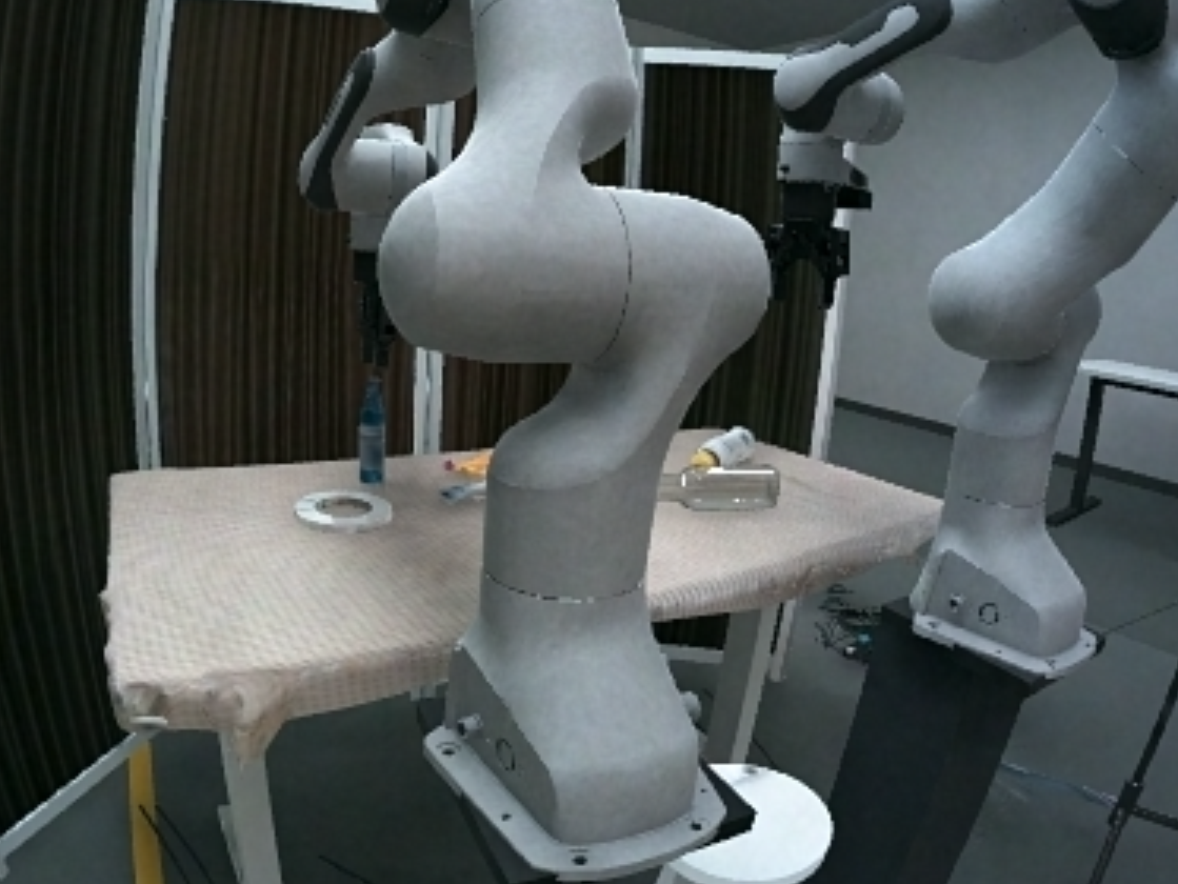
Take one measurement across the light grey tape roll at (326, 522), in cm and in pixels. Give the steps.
Real size ≈ 12.6 cm
Edge pixels: (293, 513), (391, 513)
Size in the image = 391 - 293 = 98 px
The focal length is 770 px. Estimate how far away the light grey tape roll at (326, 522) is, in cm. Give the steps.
Distance from the camera = focal length * real size / size in the image = 770 * 12.6 / 98 = 99.0 cm
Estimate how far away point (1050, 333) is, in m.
0.598
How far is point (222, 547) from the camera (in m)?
0.834
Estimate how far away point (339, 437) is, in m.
1.494
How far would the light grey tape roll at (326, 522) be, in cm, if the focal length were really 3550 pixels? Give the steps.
Distance from the camera = focal length * real size / size in the image = 3550 * 12.6 / 98 = 456.4 cm
